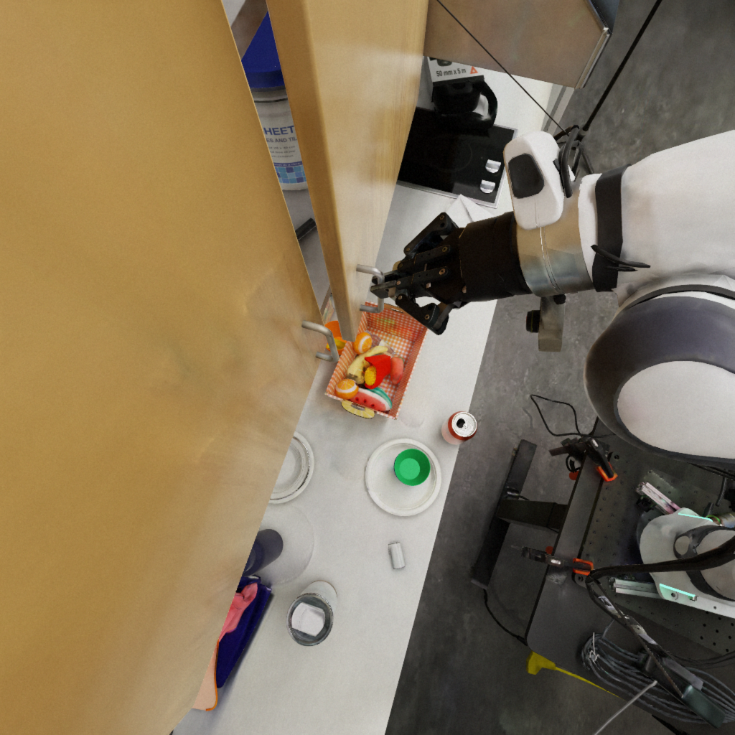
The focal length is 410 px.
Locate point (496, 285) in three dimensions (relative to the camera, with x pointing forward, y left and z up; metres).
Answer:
(0.361, -0.113, 0.072)

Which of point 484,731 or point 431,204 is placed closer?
point 431,204

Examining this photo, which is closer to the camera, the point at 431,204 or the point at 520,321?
the point at 431,204

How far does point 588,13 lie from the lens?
1.703ft

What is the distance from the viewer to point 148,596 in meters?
0.272

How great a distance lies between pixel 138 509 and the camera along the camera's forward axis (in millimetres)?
229

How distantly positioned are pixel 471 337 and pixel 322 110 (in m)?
0.922

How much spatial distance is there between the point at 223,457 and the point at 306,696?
0.828 metres

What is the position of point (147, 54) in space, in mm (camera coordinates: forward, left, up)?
(148, 79, 112)

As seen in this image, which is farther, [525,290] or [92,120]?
[525,290]

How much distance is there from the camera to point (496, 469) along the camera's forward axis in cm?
183.5

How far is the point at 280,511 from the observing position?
3.212 feet

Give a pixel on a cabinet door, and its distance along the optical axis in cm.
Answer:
(349, 161), 31.2 cm

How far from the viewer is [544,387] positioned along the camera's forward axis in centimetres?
193.5

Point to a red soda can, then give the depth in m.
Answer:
(465, 425), 0.911 m

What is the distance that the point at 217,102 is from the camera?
193mm

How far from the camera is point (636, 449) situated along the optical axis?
958 mm

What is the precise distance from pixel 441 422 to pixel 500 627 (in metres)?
1.157
